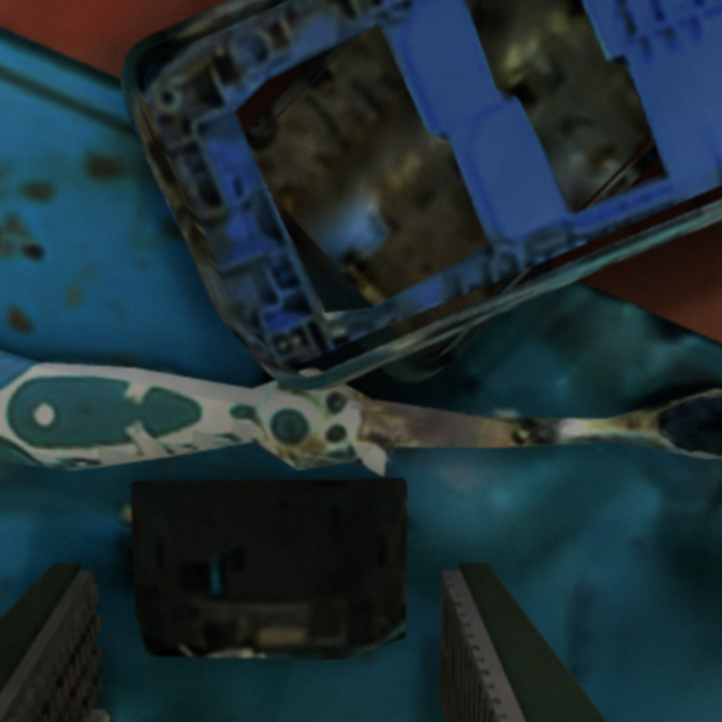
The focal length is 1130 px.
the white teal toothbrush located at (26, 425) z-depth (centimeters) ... 18.4
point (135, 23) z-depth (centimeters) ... 18.7
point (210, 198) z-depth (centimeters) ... 17.7
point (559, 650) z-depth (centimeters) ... 20.3
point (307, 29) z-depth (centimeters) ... 17.4
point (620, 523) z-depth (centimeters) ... 20.1
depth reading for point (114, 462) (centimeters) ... 19.0
